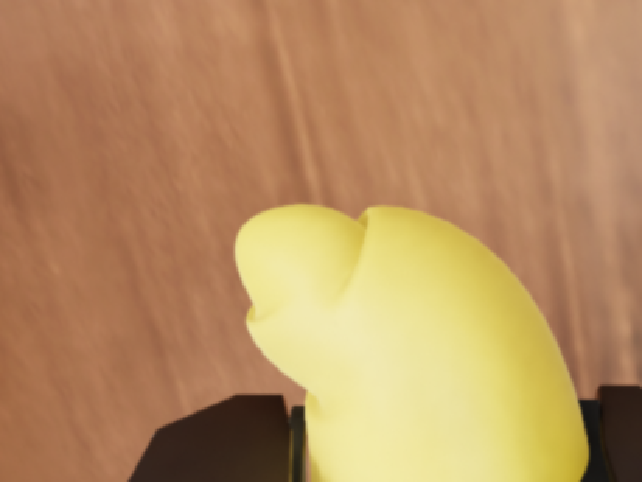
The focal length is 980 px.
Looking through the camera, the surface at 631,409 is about eight centimetres away.
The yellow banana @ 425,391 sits seven centimetres from the camera.
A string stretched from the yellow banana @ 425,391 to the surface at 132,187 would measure eight centimetres.
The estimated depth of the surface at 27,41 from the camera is thirteen centimetres.
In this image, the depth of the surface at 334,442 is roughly seven centimetres.
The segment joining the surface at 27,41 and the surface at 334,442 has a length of eight centimetres.
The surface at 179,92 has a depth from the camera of fourteen centimetres.
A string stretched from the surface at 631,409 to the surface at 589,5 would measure seven centimetres.
